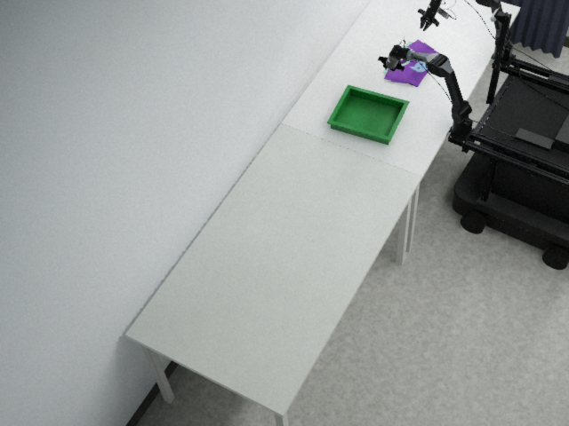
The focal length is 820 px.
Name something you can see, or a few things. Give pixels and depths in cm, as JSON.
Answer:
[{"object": "tub", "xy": [372, 107], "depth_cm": 431.2}]

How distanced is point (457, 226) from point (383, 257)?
483mm

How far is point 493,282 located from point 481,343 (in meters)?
0.391

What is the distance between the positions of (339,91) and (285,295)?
50.88 inches

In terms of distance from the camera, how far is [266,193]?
4.020 metres

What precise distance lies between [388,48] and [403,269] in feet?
4.081

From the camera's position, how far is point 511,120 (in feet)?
13.976

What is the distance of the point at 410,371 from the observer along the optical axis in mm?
4227

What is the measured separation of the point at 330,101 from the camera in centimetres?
436.2

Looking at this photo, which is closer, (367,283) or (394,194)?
(394,194)

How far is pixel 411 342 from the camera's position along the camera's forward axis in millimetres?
4326

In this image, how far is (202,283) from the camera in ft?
12.254

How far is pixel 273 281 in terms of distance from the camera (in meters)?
3.719

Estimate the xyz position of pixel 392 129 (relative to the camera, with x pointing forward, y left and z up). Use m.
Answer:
(4.146, -0.548, 0.426)

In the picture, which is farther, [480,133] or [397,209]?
[480,133]

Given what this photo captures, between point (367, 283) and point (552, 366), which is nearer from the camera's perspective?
point (552, 366)

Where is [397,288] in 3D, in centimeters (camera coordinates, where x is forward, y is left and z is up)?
(452.2, -62.7, -42.0)

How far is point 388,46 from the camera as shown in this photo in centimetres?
458.7
